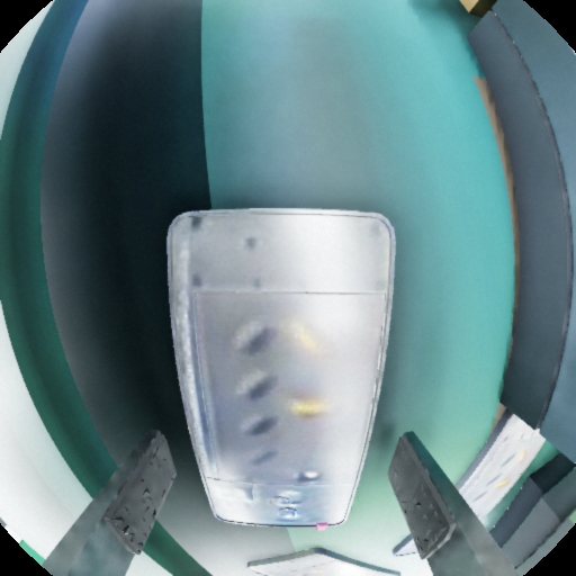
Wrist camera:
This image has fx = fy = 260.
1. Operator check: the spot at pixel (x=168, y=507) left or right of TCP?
Left
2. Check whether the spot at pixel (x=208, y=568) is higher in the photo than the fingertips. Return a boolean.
False
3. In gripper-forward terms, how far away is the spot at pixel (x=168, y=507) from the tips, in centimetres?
1.9 cm
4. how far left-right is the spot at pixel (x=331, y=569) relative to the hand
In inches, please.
1.5 in right
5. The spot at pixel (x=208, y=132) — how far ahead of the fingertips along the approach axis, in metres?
0.016 m
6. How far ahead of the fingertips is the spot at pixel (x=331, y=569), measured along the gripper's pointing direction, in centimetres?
1.1 cm
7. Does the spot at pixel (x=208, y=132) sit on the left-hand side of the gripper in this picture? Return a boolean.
True
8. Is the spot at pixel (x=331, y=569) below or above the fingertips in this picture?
Below
